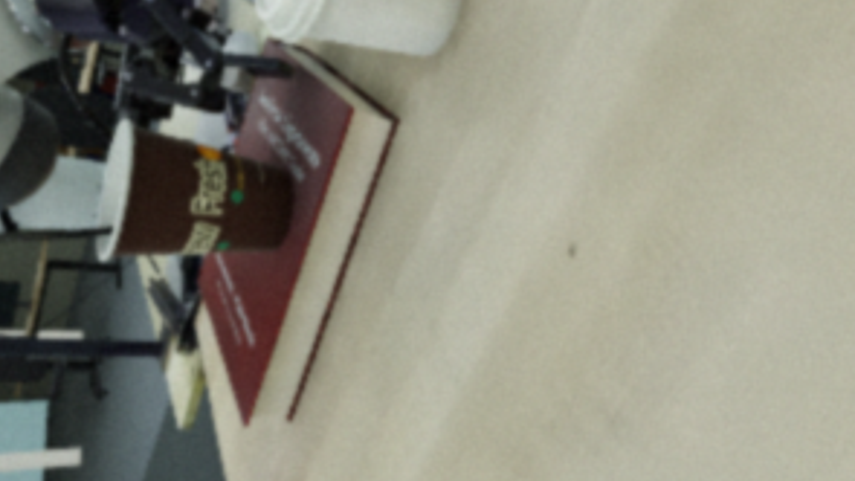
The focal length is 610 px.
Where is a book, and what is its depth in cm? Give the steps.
Position in the image: (279, 343)
Opposite edges: (238, 411), (335, 69)
Apparent size = sqrt((335 - 238)**2 + (411 - 69)**2) = 355 px
Physical size ~ 25.9 cm
Distance from the camera = focal length * physical size / apparent size = 610 * 25.9 / 355 = 44.5 cm
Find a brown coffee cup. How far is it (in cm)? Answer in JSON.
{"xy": [160, 204], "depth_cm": 35.6}
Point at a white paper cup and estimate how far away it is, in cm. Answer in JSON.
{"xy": [418, 1], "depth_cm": 33.4}
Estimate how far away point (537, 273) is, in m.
0.269
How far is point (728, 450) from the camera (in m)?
0.190
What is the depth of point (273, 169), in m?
0.418
